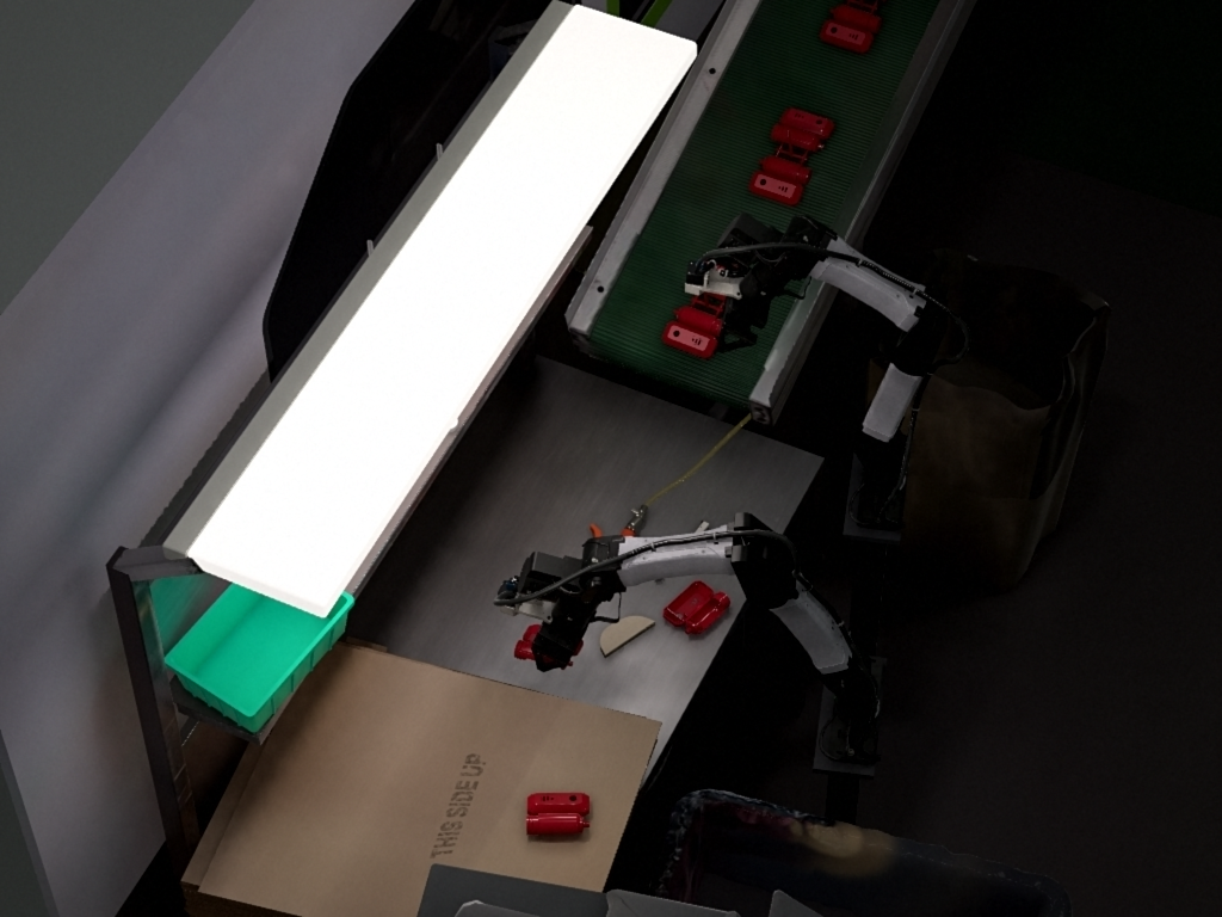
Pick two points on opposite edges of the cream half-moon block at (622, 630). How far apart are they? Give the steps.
True span ≈ 9.0 cm
Edge pixels: (600, 646), (644, 617)
Span in the image = √((644 − 600)² + (646 − 617)²) = 53 px
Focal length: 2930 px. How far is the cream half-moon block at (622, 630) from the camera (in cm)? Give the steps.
Depth = focal length × true span / span in the image = 2930 × 9.0 / 53 = 497.5 cm
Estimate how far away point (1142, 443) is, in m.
5.915
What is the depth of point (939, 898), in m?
4.609
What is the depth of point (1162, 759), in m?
5.444
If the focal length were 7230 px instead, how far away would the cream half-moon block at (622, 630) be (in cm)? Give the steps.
Depth = focal length × true span / span in the image = 7230 × 9.0 / 53 = 1227.7 cm
